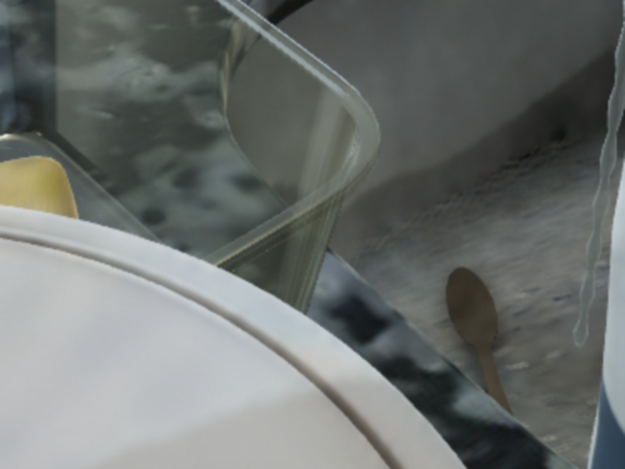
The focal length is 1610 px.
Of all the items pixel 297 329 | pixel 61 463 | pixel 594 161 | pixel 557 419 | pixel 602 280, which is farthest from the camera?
pixel 594 161

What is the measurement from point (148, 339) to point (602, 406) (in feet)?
0.316

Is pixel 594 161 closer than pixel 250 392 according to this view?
No

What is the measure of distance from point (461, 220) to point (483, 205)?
0.014 metres

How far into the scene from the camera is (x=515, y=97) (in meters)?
0.739

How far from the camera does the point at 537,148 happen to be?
30.03 inches

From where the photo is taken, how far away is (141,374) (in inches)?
7.66

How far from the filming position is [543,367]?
2.252 ft

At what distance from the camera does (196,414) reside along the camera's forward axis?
7.49 inches

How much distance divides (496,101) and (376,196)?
0.240ft

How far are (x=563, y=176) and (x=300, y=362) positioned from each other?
1.916 feet

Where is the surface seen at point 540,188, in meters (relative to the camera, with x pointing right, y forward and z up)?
(0.108, 0.763, 0.022)

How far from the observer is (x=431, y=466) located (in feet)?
0.618

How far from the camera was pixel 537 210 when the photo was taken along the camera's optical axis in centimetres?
75.7

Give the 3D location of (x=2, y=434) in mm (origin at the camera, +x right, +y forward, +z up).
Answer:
(-36, 186, -23)

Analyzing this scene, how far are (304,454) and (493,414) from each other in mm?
260

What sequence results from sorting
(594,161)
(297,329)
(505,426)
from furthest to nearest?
1. (594,161)
2. (505,426)
3. (297,329)

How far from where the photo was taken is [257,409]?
0.629 feet

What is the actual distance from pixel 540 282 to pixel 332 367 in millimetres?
533

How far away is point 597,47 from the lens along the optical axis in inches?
29.80

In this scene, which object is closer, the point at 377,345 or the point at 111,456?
the point at 111,456

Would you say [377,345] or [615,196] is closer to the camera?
[377,345]

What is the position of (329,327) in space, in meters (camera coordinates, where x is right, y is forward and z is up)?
(0.005, 0.465, -0.027)
